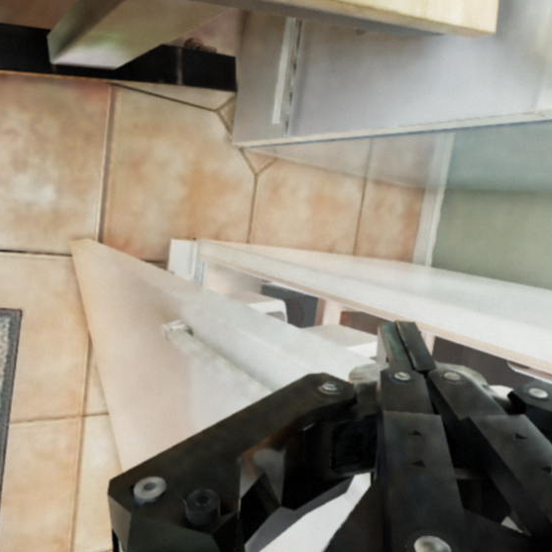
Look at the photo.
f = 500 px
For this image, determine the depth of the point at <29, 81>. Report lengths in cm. 94.6 cm
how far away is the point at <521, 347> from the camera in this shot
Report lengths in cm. 48.2 cm
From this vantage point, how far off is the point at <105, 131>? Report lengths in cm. 102.8 cm
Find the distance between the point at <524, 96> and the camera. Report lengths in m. 0.552 m
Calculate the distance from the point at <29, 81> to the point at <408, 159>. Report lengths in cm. 72.3 cm
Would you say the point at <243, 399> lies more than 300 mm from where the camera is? Yes
